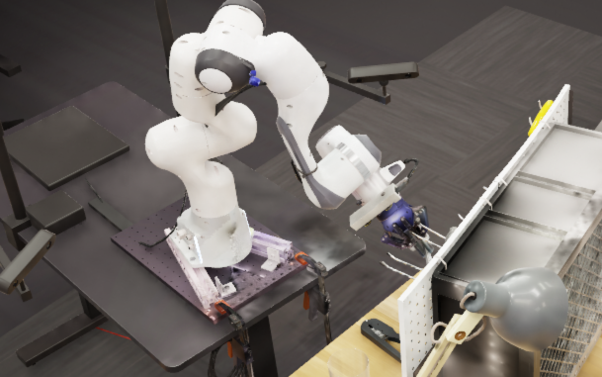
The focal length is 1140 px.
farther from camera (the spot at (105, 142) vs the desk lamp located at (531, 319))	the spot at (105, 142)
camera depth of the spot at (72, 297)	3.97 m
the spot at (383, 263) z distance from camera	2.27 m
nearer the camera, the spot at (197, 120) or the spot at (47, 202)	the spot at (197, 120)
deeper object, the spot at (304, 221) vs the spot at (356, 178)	the spot at (304, 221)
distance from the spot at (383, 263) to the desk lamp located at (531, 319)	0.39 m
